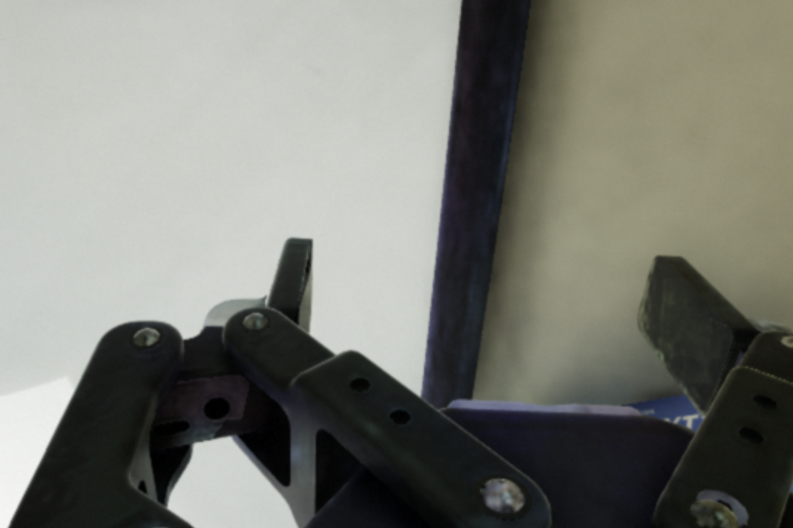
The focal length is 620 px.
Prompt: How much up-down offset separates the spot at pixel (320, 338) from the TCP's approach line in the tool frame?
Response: Offset is 0.059 m down.

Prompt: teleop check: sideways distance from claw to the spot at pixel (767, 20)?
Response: I'd say 0.086 m to the right.

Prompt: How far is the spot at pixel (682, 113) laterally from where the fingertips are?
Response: That's 0.069 m to the right.

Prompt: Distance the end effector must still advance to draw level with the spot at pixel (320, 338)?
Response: The spot at pixel (320, 338): 0.047 m.

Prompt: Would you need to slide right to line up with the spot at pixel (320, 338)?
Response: No.

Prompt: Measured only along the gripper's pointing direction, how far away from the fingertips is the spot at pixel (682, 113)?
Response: 0.040 m ahead.

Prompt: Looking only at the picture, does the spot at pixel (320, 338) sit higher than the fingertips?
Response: No.

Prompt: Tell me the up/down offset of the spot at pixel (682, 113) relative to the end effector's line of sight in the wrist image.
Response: Estimate: 0.031 m up.

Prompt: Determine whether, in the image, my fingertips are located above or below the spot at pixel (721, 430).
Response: The fingertips appear above the spot at pixel (721, 430) in the image.

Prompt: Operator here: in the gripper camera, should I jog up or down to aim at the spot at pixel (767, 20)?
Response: The answer is up.

